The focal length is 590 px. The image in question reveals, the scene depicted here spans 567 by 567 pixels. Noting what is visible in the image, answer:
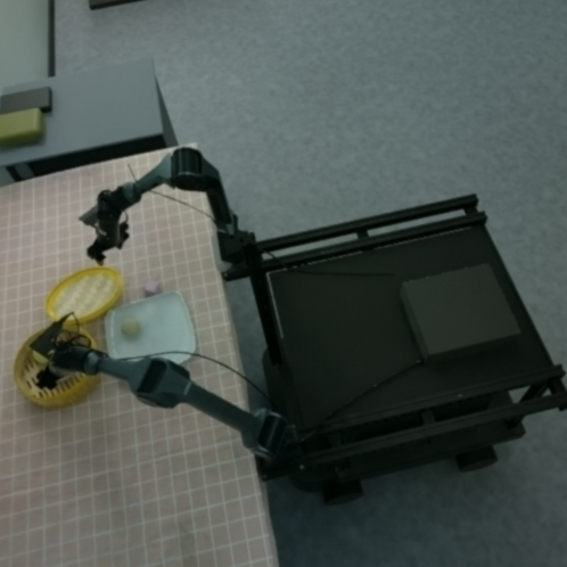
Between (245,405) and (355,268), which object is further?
(355,268)

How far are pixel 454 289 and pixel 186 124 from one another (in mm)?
2026

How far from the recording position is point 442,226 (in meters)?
1.810

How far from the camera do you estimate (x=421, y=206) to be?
1854 mm

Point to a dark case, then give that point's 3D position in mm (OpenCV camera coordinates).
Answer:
[39, 101], at (-907, -677, 2210)

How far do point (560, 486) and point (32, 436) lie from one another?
5.746 feet

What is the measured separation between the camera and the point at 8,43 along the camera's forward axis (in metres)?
2.816

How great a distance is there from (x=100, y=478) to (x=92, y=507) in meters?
0.067

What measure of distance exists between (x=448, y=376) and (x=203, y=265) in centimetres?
77.8

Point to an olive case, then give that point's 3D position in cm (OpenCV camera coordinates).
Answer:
(7, 131), at (-97.8, -54.1, 211.3)

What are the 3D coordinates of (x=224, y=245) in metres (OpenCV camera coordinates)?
(-0.114, -0.075, 1.157)

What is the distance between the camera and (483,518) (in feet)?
6.766

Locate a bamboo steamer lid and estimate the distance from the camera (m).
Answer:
(87, 304), 1.723 m

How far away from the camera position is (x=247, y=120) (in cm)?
315.4

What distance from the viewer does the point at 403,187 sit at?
9.302ft

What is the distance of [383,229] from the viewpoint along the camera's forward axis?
2.720 m

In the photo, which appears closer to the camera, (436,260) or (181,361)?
(181,361)

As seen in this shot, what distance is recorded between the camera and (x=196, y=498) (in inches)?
57.19

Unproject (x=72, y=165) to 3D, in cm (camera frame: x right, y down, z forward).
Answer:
(-77.1, -43.2, 217.4)

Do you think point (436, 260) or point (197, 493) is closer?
point (197, 493)
